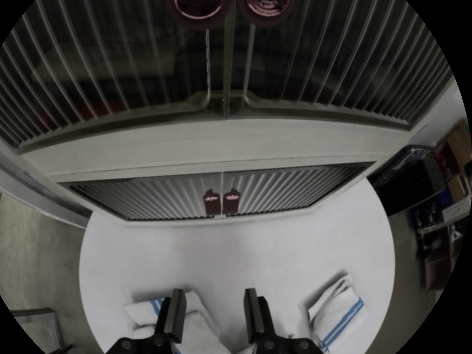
* **L/R of the white towel near [336, 324] w.r.t. gripper:** right
* **the white stacked cabinet near [181, 183] offset from fingertips:** left by 1.4 inches / up by 2.0 inches / forward by 3.5 inches
* **tip-to-spot at pixel [219, 169] offset:** right by 0.1 inches / up by 2.9 inches / forward by 2.4 inches
* **EE-frame vertical error the white towel near [336, 324]:** down by 10.2 inches
* **range to the spot at pixel [101, 253] from gripper tips:** 14.9 inches
* **sideways alignment to the spot at pixel [351, 250]:** right by 13.5 inches
* **fingertips to the white towel near [336, 324] along approach axis:** 1.6 inches
